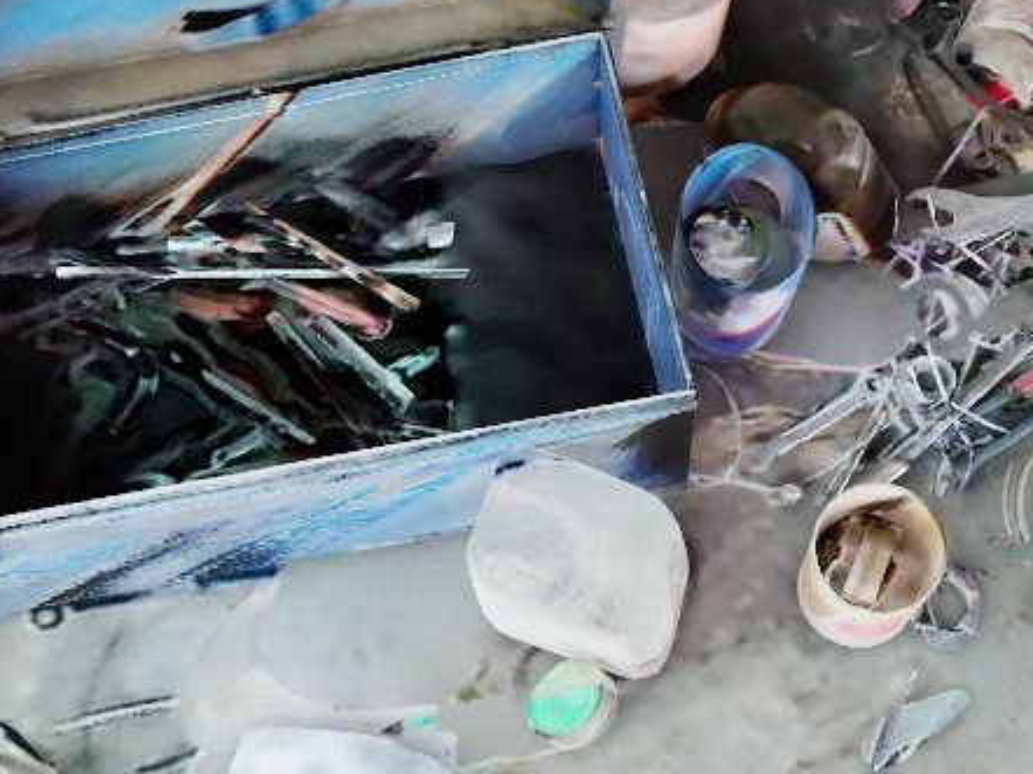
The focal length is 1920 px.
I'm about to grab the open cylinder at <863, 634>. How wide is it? The span of the open cylinder at <863, 634> from edge to edge is 9 centimeters.
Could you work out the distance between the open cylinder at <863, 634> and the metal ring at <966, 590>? Taking depth into account, the open cylinder at <863, 634> and the metal ring at <966, 590> are 10 centimeters apart.
